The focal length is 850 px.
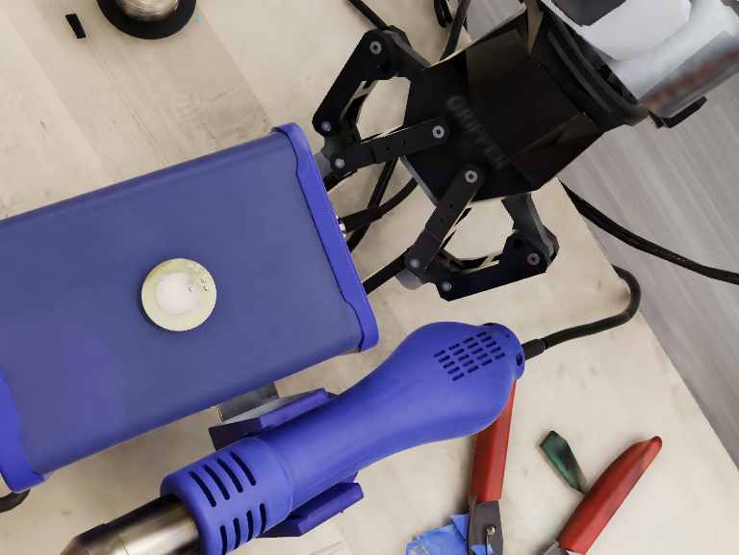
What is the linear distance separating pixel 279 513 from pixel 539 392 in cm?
22.3

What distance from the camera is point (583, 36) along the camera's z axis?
317mm

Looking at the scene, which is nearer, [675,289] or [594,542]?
[594,542]

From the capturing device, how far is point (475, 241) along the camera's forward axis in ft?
1.665

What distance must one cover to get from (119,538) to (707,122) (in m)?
1.617

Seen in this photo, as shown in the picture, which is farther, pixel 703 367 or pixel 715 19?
pixel 703 367

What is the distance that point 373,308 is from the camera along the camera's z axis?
48.6 cm

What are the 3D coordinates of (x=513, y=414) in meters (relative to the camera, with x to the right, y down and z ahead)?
(0.084, 0.080, 0.500)

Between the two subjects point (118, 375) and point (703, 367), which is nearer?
point (118, 375)

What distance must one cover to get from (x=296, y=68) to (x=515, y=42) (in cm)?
17.1

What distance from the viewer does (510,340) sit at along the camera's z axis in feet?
1.358

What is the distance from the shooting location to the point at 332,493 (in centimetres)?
35.5

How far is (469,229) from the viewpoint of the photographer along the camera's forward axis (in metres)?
0.507

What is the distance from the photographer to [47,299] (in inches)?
12.24

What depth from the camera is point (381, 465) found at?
47.6 cm

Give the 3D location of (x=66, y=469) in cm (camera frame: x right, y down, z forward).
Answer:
(-15.4, 9.8, 43.5)

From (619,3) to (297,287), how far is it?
0.521 ft
